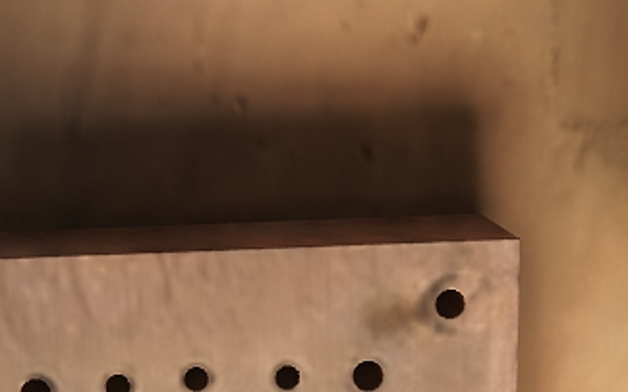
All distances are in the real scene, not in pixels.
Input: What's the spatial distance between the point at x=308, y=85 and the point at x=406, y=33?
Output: Roughly 17 millimetres.
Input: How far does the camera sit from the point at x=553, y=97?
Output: Roughly 154 millimetres.
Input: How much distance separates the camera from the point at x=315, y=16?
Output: Roughly 147 millimetres.
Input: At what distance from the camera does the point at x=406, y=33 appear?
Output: Roughly 149 millimetres.
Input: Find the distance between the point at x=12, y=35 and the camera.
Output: Roughly 142 millimetres.
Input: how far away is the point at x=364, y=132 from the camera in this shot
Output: Roughly 151 millimetres.
